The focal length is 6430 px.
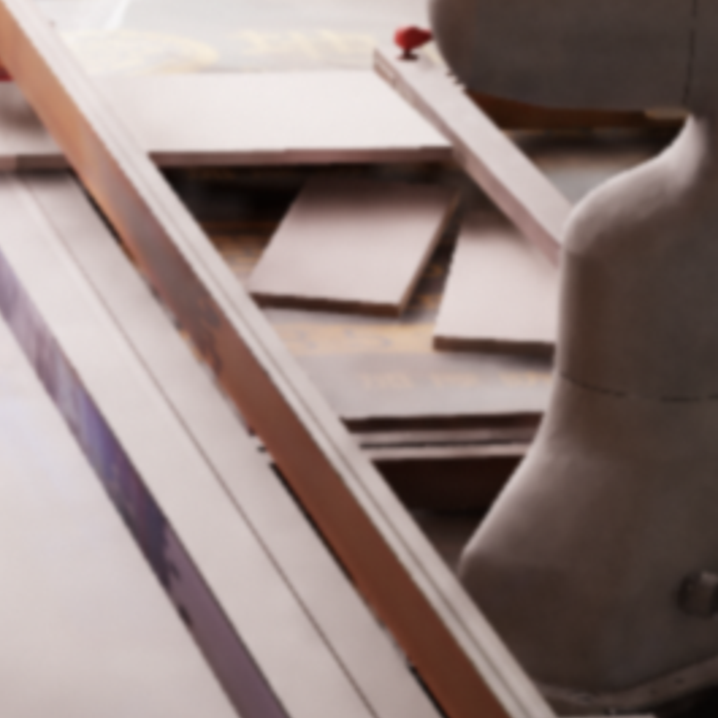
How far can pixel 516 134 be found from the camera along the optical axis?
4.399m

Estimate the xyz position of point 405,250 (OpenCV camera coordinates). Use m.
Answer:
(0.029, -0.068, 4.039)

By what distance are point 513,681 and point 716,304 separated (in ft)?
1.519

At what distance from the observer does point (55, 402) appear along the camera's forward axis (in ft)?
12.268

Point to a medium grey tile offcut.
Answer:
[321, 234]

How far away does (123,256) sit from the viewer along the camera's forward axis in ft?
12.828

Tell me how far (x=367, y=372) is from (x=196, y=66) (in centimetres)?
70.6

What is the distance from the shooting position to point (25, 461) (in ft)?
11.928

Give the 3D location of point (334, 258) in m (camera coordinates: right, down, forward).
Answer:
(-0.015, -0.063, 4.021)

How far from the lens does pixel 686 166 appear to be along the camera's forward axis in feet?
10.667

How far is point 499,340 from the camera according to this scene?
387.6cm

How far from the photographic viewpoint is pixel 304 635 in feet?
10.607

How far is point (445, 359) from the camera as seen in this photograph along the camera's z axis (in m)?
3.869
